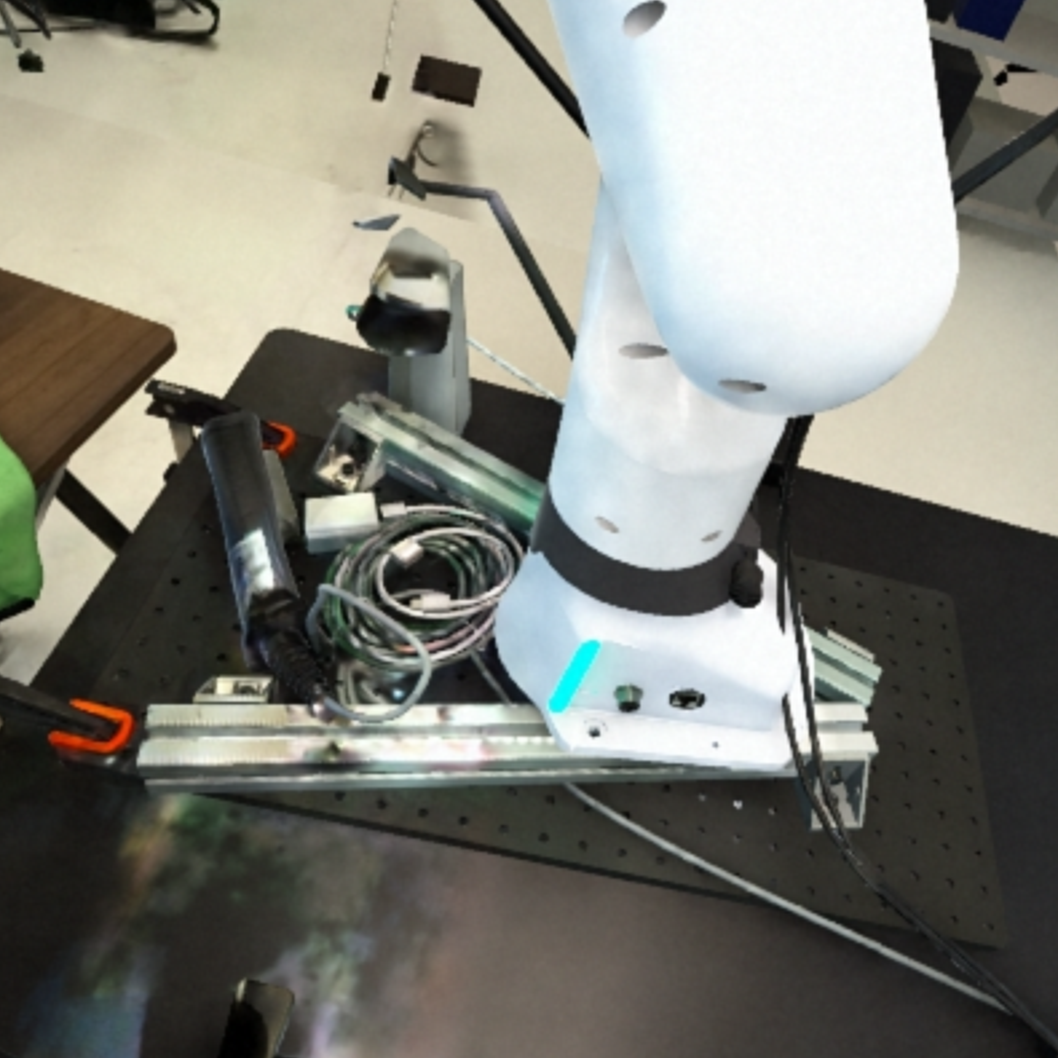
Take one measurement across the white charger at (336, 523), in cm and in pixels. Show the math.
Physical span ≈ 5.0 cm
Opposite edges: (305, 527), (377, 518)
Apparent span = √((377 - 305)² + (527 - 518)²) = 73 px
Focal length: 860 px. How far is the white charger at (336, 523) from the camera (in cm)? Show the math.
Distance = focal length × physical span / apparent span = 860 × 5.0 / 73 = 58.9 cm
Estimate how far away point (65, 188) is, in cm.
195.2
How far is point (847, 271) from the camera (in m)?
0.245
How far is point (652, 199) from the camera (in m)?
0.262
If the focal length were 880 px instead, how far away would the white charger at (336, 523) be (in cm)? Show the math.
Distance = focal length × physical span / apparent span = 880 × 5.0 / 73 = 60.3 cm
